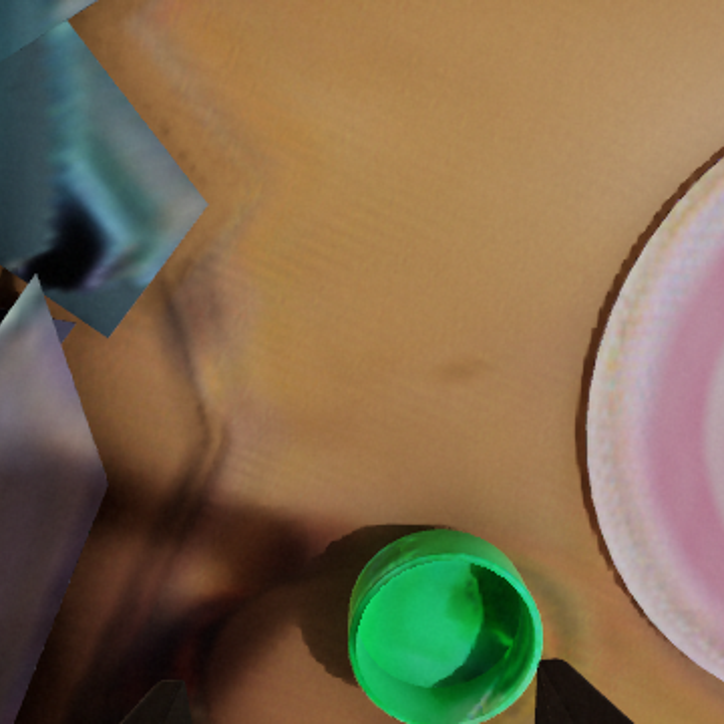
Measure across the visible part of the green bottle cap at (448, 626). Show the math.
Physical span ≈ 3.0 cm
Endpoints: (348, 626), (542, 626)
Span in pixels = 542 - 348 = 194 px
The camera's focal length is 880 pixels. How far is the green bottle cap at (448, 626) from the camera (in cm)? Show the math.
Distance from the camera = focal length * physical span / span in pixels = 880 * 3.0 / 194 = 13.6 cm
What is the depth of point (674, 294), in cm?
13.4
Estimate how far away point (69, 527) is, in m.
0.13
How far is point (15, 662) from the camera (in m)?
0.14
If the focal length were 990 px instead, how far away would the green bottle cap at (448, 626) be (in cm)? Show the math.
Distance from the camera = focal length * physical span / span in pixels = 990 * 3.0 / 194 = 15.3 cm
